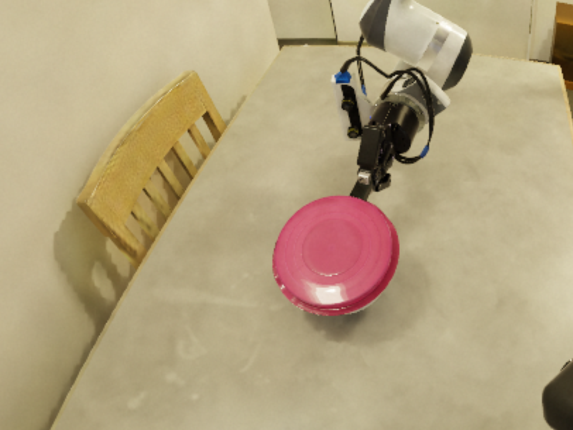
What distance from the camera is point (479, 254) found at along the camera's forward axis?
70.4 centimetres

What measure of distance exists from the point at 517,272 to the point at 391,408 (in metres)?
0.29

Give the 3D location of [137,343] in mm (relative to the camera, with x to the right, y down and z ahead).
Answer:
(-236, 200, 705)

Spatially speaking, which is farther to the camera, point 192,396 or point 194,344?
point 194,344

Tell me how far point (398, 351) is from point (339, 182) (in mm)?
356

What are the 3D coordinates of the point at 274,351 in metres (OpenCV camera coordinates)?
(-0.017, 0.194, 0.653)

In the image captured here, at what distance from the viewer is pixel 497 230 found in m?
0.73

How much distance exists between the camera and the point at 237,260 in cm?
78.5

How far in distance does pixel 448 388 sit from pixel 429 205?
333 millimetres

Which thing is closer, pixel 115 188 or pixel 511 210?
pixel 511 210

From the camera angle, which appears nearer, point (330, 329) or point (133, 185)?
point (330, 329)

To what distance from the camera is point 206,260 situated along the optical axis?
0.80m

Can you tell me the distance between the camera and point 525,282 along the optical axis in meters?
0.65

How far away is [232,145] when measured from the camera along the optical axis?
3.321 feet

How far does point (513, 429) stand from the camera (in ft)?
1.67

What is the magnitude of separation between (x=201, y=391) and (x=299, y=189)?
0.41m

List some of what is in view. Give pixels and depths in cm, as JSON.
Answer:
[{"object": "wooden chair", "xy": [109, 191], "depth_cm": 81.2}]

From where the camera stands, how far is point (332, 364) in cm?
62.3
